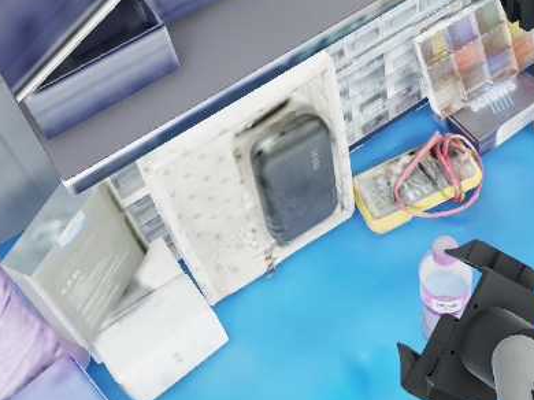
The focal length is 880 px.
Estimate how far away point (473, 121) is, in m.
1.275
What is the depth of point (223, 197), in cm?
119.3
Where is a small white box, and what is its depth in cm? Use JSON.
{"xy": [162, 360], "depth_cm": 109.0}
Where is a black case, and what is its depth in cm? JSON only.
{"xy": [297, 162], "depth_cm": 109.9}
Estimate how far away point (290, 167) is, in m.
1.099
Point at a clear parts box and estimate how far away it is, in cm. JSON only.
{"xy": [470, 56], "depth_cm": 125.4}
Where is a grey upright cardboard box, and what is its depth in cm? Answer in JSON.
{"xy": [93, 248], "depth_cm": 104.2}
